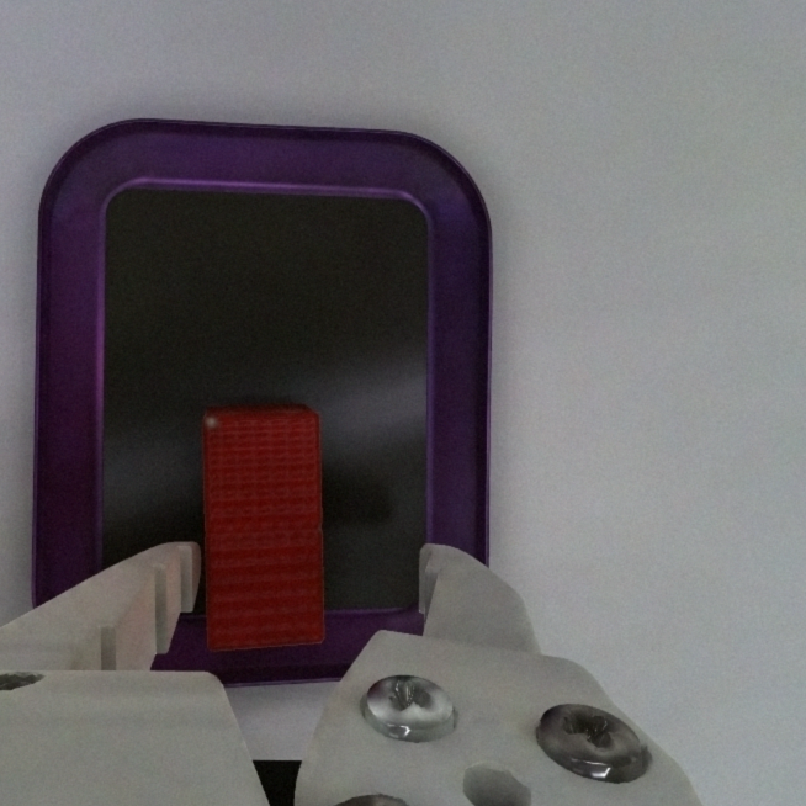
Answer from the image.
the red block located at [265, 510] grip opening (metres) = 0.02
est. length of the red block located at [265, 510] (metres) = 0.04
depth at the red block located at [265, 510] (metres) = 0.11
